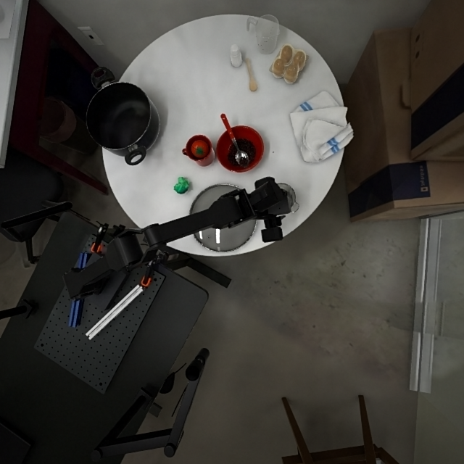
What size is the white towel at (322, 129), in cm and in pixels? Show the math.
Real size ~ 20.6 cm
Edges: (305, 102), (336, 152)
Size in pixels = sqrt((336 - 305)**2 + (152 - 102)**2) = 59 px
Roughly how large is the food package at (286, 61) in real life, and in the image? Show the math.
Real size ~ 9.7 cm
Edges: (276, 56), (301, 70)
Size in pixels = sqrt((301 - 276)**2 + (70 - 56)**2) = 29 px
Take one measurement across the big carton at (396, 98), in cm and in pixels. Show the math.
Real size ~ 81.4 cm
Edges: (390, 29), (409, 218)
Size in pixels = sqrt((409 - 390)**2 + (218 - 29)**2) = 190 px
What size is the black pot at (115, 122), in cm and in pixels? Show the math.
Real size ~ 26.0 cm
Edges: (92, 99), (155, 139)
Size in pixels = sqrt((155 - 92)**2 + (139 - 99)**2) = 75 px
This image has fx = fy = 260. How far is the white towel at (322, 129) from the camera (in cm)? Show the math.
Distance from the camera = focal length * real size / size in pixels = 260 * 20.6 / 59 = 90.8 cm
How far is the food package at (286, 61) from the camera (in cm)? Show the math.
Distance from the camera = focal length * real size / size in pixels = 260 * 9.7 / 29 = 87.0 cm
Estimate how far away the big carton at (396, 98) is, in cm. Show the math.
Distance from the camera = focal length * real size / size in pixels = 260 * 81.4 / 190 = 111.4 cm
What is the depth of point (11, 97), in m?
1.097
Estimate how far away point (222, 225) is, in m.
0.602
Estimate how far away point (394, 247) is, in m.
1.543
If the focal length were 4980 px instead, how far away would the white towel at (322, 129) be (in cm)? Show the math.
Distance from the camera = focal length * real size / size in pixels = 4980 * 20.6 / 59 = 1738.8 cm
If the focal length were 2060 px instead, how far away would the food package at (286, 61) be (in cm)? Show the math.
Distance from the camera = focal length * real size / size in pixels = 2060 * 9.7 / 29 = 689.0 cm
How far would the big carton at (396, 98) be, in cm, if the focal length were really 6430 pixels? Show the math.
Distance from the camera = focal length * real size / size in pixels = 6430 * 81.4 / 190 = 2754.7 cm
